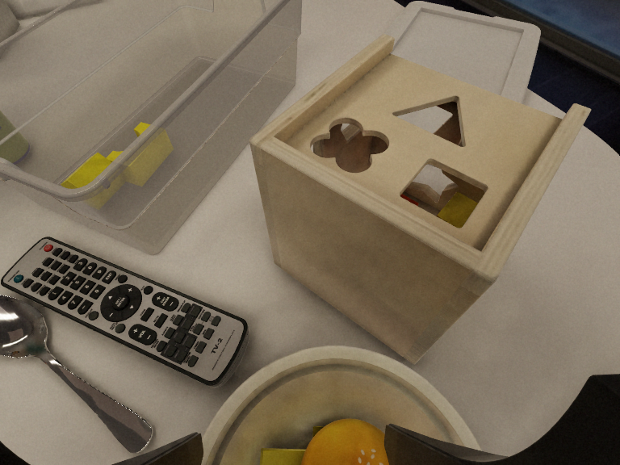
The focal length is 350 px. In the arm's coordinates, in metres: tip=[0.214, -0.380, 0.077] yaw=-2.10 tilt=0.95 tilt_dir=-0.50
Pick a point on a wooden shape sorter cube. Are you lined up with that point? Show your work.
Wooden shape sorter cube: at (321, 201)
Where the gripper would land if lowered vertically: (302, 447)
Error right in the picture: about 0.017 m
Error up in the picture: about 0.107 m
Picture right, in the arm's axes = (cos(yaw), sin(yaw)) = (cos(-2.10), sin(-2.10)) = (-0.505, -0.863)
Picture up, in the arm's axes = (-sin(yaw), cos(yaw)) = (0.863, -0.505)
Move = error right * picture right + error up * picture up = 0.017 * (-0.505, -0.863) + 0.107 * (0.863, -0.505) = (0.084, -0.069) m
New position = tip + move = (0.214, -0.380) + (0.084, -0.069) = (0.298, -0.449) m
Length of the move = sqrt(0.084^2 + (-0.069)^2) = 0.109 m
Lined up (within 0.02 m)? 0.109 >= 0.02, so no
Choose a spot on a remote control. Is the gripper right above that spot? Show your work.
Remote control: at (149, 321)
Where the gripper would land if lowered vertically: (302, 447)
Error right in the picture: about -0.110 m
Error up in the picture: about 0.084 m
Picture right, in the arm's axes = (cos(yaw), sin(yaw)) = (cos(-2.10), sin(-2.10)) = (-0.505, -0.863)
Picture up, in the arm's axes = (-sin(yaw), cos(yaw)) = (0.863, -0.505)
Move = error right * picture right + error up * picture up = -0.110 * (-0.505, -0.863) + 0.084 * (0.863, -0.505) = (0.128, 0.053) m
New position = tip + move = (0.214, -0.380) + (0.128, 0.053) = (0.342, -0.327) m
Length of the move = sqrt(0.128^2 + 0.053^2) = 0.139 m
Lined up (within 0.02 m)? 0.139 >= 0.02, so no
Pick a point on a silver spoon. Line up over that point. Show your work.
Silver spoon: at (18, 318)
Where the gripper would land if lowered vertically: (302, 447)
Error right in the picture: about -0.223 m
Error up in the picture: about 0.098 m
Picture right, in the arm's axes = (cos(yaw), sin(yaw)) = (cos(-2.10), sin(-2.10)) = (-0.505, -0.863)
Picture up, in the arm's axes = (-sin(yaw), cos(yaw)) = (0.863, -0.505)
Move = error right * picture right + error up * picture up = -0.223 * (-0.505, -0.863) + 0.098 * (0.863, -0.505) = (0.197, 0.143) m
New position = tip + move = (0.214, -0.380) + (0.197, 0.143) = (0.411, -0.237) m
Length of the move = sqrt(0.197^2 + 0.143^2) = 0.243 m
Lined up already (within 0.02 m)? 0.243 >= 0.02, so no
